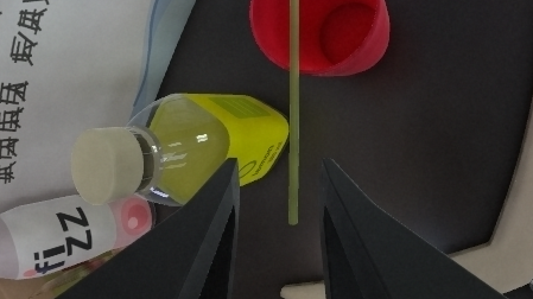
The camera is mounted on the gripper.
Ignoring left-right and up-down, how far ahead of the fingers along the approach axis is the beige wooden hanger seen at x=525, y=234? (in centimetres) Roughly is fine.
4cm
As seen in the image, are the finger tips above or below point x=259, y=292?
above
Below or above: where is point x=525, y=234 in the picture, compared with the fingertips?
below
